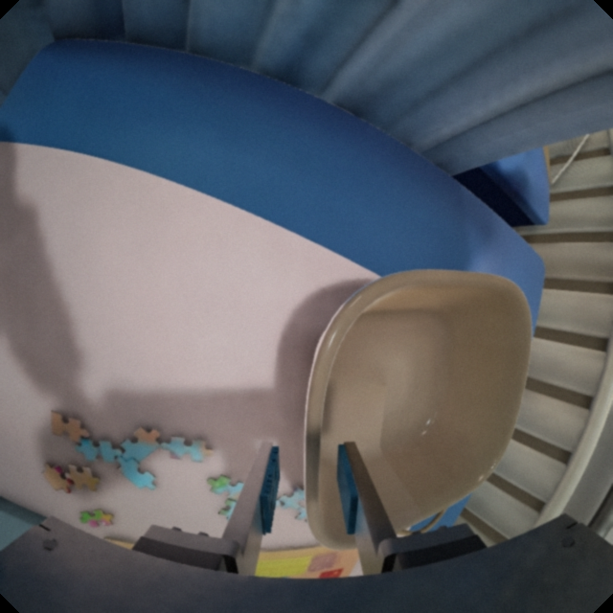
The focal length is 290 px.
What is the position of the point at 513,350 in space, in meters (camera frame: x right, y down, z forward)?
(0.183, 0.039, 0.209)

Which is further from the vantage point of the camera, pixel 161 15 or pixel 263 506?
pixel 161 15

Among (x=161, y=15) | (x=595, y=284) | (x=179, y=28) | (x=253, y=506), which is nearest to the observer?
(x=253, y=506)

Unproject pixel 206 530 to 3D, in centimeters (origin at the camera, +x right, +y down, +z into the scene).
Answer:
(-9.4, 20.9, 20.3)

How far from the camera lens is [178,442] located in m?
0.186

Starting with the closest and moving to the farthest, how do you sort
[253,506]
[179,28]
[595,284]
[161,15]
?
[253,506] < [161,15] < [179,28] < [595,284]

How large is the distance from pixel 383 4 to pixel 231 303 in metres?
0.247

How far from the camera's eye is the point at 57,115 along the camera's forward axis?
5.08 inches

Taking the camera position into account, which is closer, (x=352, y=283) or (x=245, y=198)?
(x=245, y=198)

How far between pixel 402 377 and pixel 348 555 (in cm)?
24.2

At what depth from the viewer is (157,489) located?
18.5cm

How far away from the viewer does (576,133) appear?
12.3 centimetres

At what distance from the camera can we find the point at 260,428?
0.696 feet

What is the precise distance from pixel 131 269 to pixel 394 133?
275mm

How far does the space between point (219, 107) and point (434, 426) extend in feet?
1.155

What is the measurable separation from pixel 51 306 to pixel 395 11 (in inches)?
12.45

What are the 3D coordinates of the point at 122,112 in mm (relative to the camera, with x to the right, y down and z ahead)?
(-137, -144, 150)

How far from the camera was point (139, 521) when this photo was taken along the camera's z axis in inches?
7.08

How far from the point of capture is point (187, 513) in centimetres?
19.6

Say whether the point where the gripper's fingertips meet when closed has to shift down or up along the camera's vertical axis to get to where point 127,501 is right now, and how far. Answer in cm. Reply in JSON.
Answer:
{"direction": "down", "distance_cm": 8.8}

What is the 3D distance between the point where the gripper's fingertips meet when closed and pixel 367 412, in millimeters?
120

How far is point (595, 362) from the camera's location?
25.3 centimetres

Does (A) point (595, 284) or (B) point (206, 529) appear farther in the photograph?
(A) point (595, 284)

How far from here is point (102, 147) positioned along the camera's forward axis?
0.491ft

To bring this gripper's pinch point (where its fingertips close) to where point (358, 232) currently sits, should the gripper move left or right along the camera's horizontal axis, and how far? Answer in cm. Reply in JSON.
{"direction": "right", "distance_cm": 4.1}

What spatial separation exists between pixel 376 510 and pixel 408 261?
212 mm

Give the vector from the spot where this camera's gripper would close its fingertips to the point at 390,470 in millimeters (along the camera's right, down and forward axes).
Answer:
(76, 70, 94)
